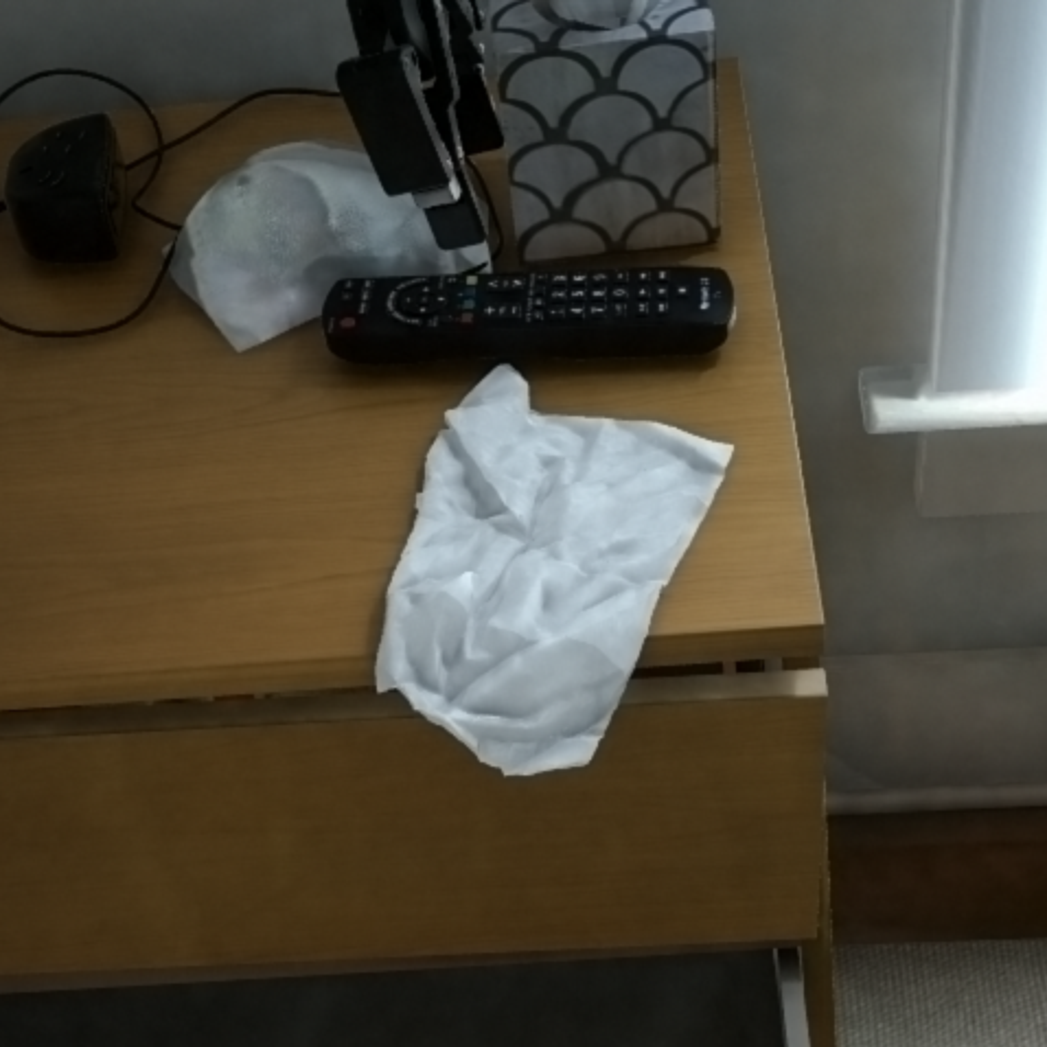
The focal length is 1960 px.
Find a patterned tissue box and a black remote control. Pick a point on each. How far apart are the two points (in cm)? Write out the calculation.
Patterned tissue box: pixel (651, 163), depth ≈ 103.8 cm
Black remote control: pixel (653, 305), depth ≈ 100.4 cm
Offset across the image ≈ 8.1 cm
Depth offset = 103.8 − 100.4 = 3.4 cm
Distance = √(offset across the image² + depth offset²) = √(8.1² + 3.4²) = 8.8 cm
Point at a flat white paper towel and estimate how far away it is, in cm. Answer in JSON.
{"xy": [535, 680], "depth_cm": 87.0}
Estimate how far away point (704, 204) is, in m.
1.058
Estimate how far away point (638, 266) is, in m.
1.073
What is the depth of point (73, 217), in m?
1.094
